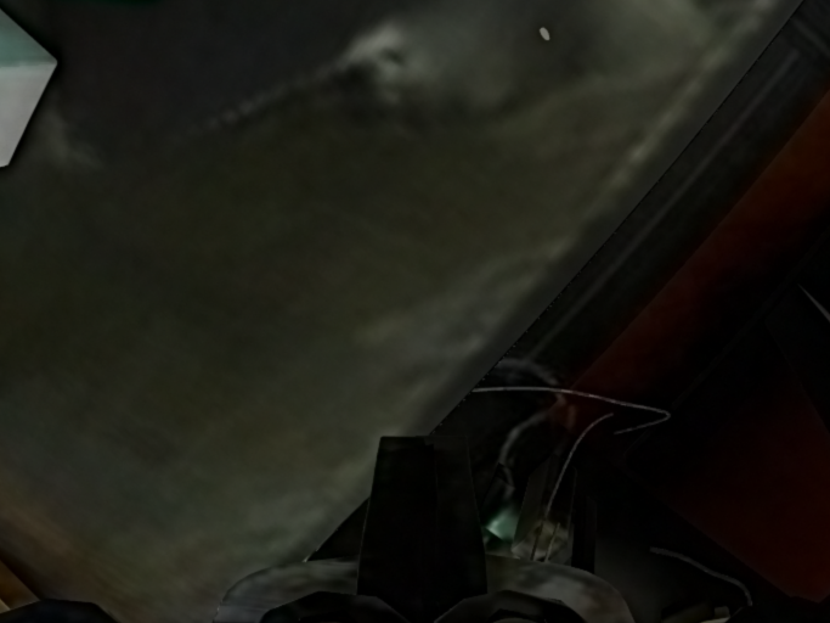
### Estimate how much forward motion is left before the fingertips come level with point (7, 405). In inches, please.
8.9

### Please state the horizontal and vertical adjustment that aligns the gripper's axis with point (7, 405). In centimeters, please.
left 20.5, down 8.5

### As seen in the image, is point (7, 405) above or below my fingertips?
above

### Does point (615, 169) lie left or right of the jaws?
right

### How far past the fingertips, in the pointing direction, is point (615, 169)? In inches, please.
6.1

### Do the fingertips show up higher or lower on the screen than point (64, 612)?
higher

